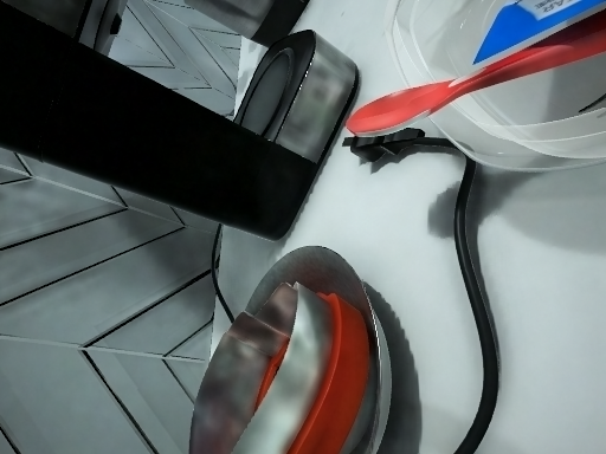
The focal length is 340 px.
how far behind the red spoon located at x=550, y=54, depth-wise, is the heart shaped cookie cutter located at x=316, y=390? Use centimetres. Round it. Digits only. 4
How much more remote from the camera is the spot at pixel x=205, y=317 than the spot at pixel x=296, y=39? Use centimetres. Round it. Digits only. 7
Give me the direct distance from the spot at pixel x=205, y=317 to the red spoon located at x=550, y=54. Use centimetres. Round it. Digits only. 34
